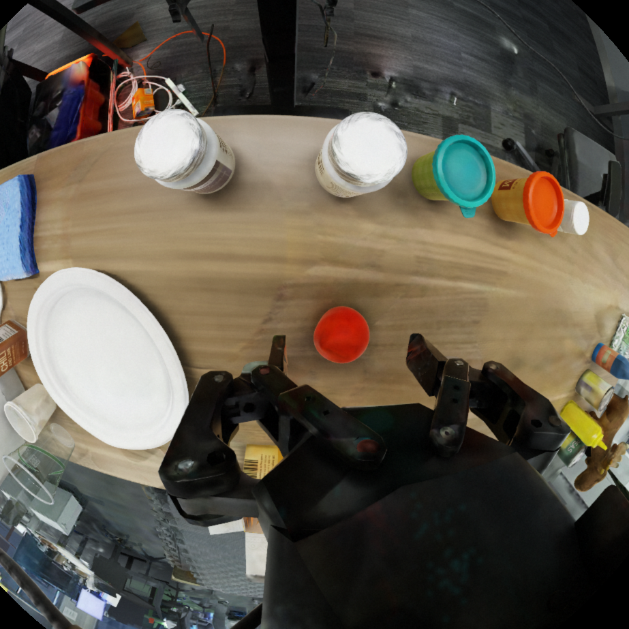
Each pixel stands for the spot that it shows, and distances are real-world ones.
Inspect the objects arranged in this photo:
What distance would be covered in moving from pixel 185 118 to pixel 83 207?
0.167 m

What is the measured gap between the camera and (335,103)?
1025 millimetres

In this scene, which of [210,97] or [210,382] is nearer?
[210,382]

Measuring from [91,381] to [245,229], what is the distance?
0.826 ft

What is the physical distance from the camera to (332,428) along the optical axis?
0.078m

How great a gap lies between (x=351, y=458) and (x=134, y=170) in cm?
25.3

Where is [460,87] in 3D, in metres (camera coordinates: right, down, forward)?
(0.782, -1.171, 0.997)

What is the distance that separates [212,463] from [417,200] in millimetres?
228

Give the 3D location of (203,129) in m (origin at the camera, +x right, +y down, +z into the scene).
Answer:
(-0.058, -0.099, 0.120)

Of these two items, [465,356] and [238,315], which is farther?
[465,356]

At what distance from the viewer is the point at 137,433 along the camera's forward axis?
0.263 metres

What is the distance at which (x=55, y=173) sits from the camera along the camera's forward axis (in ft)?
0.549

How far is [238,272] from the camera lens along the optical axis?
0.221 meters

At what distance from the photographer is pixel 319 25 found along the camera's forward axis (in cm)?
85.4

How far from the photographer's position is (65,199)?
179 mm

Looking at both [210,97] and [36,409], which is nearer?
[36,409]

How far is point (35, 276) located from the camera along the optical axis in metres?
0.199

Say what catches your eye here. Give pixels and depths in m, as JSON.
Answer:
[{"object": "red rounded toy", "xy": [334, 339], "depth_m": 0.202}, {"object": "white plate", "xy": [137, 374], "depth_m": 0.247}, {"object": "red lidded spice jar", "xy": [9, 349], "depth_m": 0.185}]
